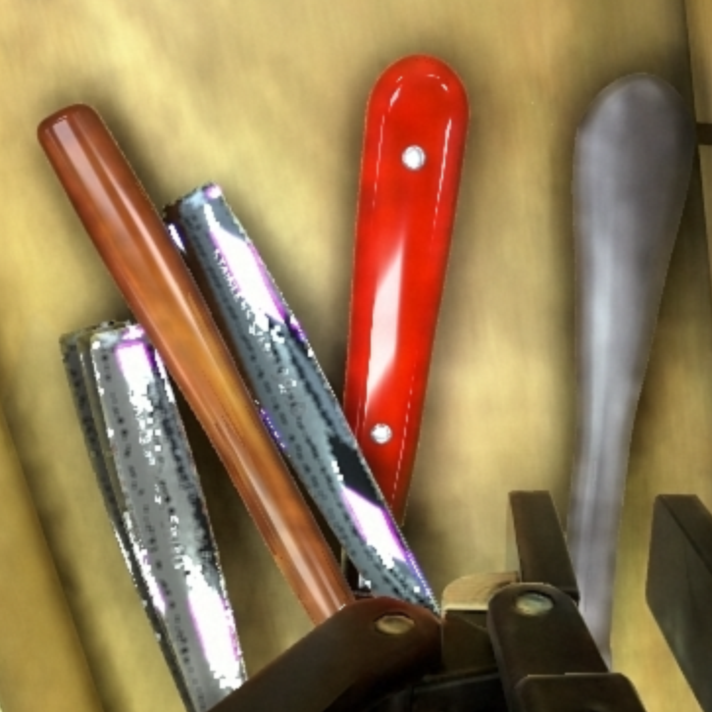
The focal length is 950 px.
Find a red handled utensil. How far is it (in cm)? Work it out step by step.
Pixel: (405, 291)
Endpoints: (351, 283), (443, 294)
Apparent span = √((443 - 351)² + (294 - 283)²) = 93 px
Real span ≈ 1.7 cm
Depth = focal length × real span / apparent span = 950 × 1.7 / 93 = 17.4 cm
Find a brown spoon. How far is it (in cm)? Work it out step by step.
Pixel: (118, 226)
Endpoints: (172, 376), (225, 346)
Apparent span = √((225 - 172)² + (376 - 346)²) = 61 px
Real span ≈ 1.1 cm
Depth = focal length × real span / apparent span = 950 × 1.1 / 61 = 17.1 cm
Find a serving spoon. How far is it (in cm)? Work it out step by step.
Pixel: (324, 469)
Endpoints: (268, 427), (335, 394)
Apparent span = √((335 - 268)² + (427 - 394)²) = 75 px
Real span ≈ 1.4 cm
Depth = focal length × real span / apparent span = 950 × 1.4 / 75 = 17.7 cm
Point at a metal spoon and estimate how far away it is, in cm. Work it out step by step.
Pixel: (150, 406)
Endpoints: (133, 529), (207, 509)
Apparent span = √((207 - 133)² + (529 - 509)²) = 77 px
Real span ≈ 1.4 cm
Depth = focal length × real span / apparent span = 950 × 1.4 / 77 = 17.3 cm
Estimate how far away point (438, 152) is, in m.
0.162
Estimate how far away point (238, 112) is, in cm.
16.9
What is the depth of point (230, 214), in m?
0.170
